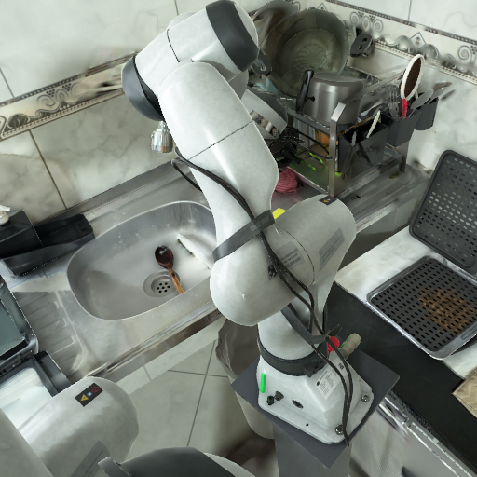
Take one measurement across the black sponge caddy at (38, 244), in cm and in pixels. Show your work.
Actual size ≈ 25.0 cm
Endpoints: (2, 263), (88, 220)
Apparent size = sqrt((88 - 2)^2 + (263 - 220)^2) = 96 px
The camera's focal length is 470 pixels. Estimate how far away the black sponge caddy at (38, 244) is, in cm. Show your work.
Depth = focal length * actual size / apparent size = 470 * 25.0 / 96 = 122.4 cm
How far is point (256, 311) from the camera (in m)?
0.61
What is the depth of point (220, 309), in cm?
63.7
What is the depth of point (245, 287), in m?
0.60
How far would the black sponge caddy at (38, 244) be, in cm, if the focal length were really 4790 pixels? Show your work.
Depth = focal length * actual size / apparent size = 4790 * 25.0 / 96 = 1247.4 cm
